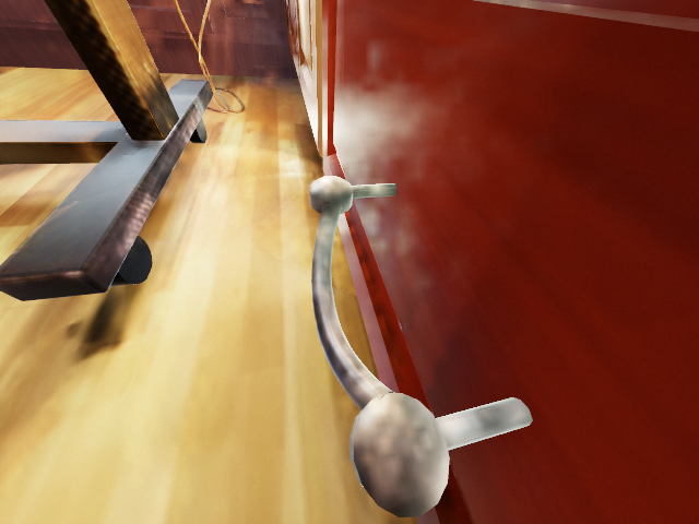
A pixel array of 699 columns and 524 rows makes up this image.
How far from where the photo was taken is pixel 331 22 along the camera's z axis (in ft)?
0.554

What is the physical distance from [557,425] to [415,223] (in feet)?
0.196

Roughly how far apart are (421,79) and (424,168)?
0.025 meters

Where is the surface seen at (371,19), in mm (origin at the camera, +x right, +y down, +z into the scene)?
(10, -104, 96)

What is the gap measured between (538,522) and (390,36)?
141mm

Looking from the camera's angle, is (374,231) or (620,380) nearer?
(620,380)

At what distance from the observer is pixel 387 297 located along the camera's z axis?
0.135 metres

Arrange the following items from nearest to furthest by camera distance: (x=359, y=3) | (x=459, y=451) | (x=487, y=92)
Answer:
1. (x=487, y=92)
2. (x=459, y=451)
3. (x=359, y=3)

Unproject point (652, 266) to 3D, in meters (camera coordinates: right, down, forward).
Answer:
(0.036, 0.001, 0.026)

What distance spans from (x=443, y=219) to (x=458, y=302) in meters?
0.023

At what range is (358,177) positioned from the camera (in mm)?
142

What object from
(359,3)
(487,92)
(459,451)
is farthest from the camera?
(359,3)

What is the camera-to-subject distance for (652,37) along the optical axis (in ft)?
0.081

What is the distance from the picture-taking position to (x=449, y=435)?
0.041m

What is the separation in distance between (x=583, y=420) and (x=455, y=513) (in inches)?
3.24

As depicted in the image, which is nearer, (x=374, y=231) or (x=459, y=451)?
(x=459, y=451)

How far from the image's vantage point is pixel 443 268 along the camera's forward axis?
2.60 inches

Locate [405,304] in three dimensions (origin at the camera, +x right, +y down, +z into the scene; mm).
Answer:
(24, 18, 95)

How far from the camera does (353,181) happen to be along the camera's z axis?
0.513 feet

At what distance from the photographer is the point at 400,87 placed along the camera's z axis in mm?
79

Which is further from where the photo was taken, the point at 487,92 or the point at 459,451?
the point at 459,451

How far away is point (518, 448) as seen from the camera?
1.88 inches

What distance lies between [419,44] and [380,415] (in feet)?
0.313
